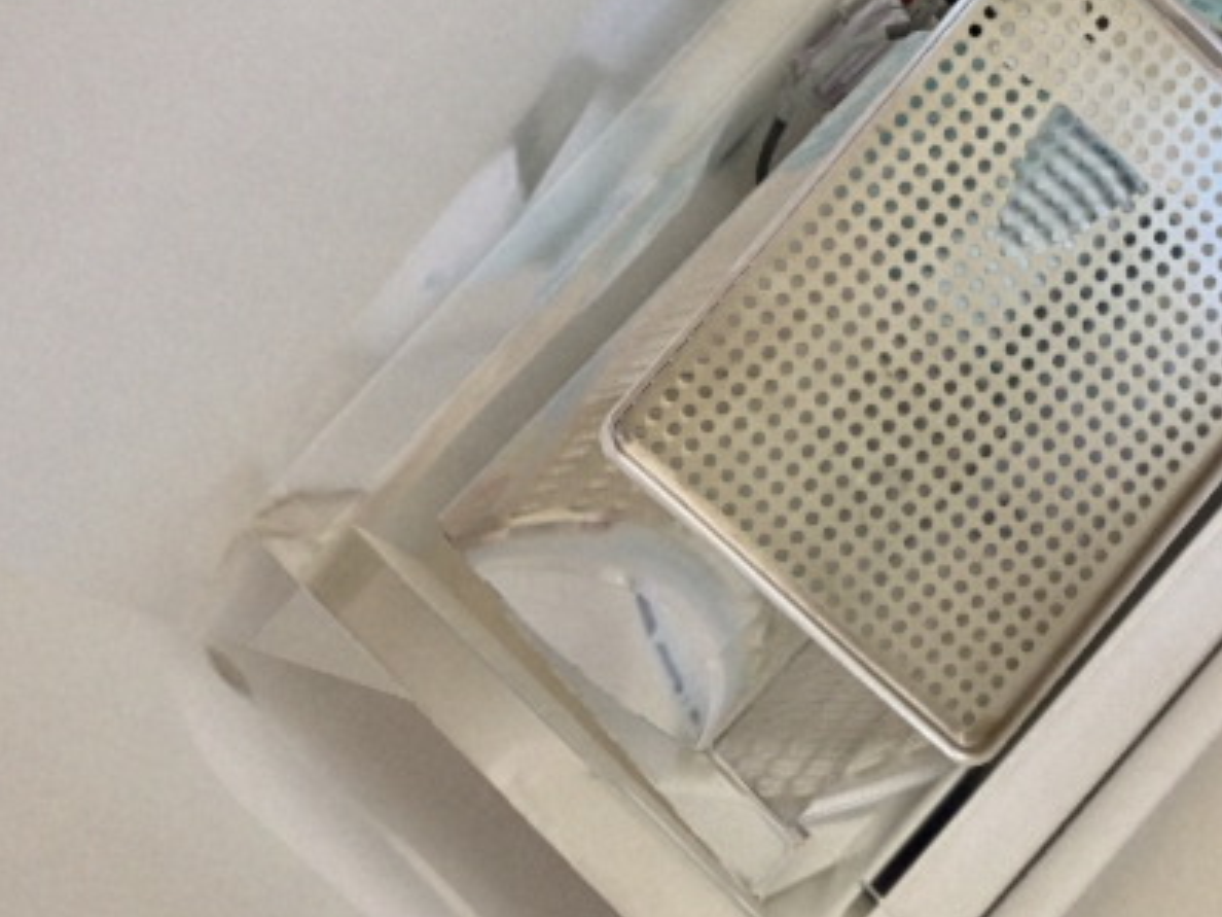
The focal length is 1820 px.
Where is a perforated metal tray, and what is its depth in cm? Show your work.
Position in the image: (745, 279)
Endpoints: (818, 165), (1209, 496)
Apparent size = sqrt((1209 - 818)^2 + (496 - 165)^2) = 512 px
True size ≈ 22.2 cm
Depth = focal length * true size / apparent size = 1820 * 22.2 / 512 = 78.9 cm
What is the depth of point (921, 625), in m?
0.771
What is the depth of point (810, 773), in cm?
83.9
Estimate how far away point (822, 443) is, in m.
0.758
